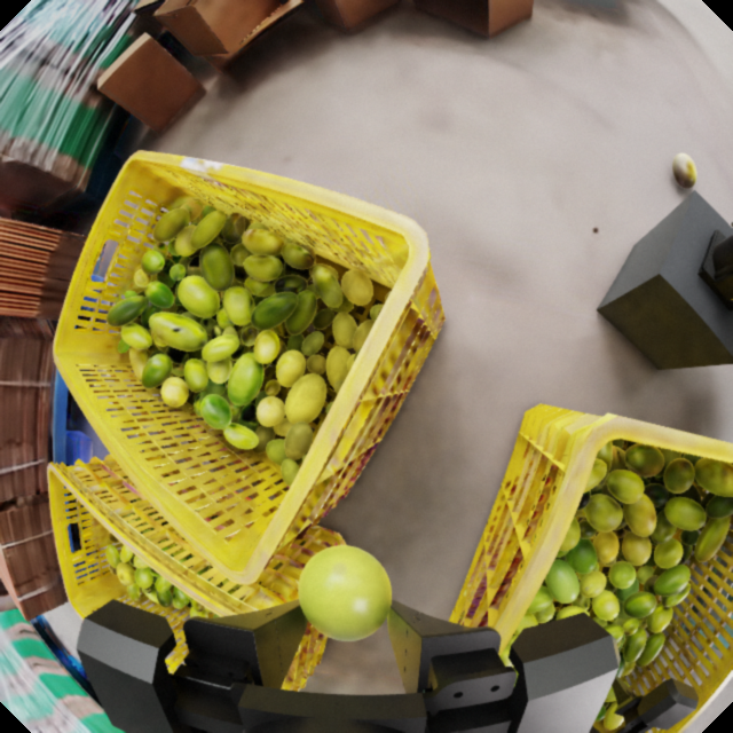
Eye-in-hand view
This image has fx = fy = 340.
Tell me the distance from the viewpoint to the middling light green fruit at [214, 222].
Answer: 42.4 centimeters.
How much is the distance from point [213, 73] to point [504, 167]?
Answer: Roughly 89.3 centimeters in a straight line.
What's farther from the viewpoint: the middling olive-green fruit at [302, 440] or the yellow crate at [336, 462]?
Answer: The middling olive-green fruit is deeper.
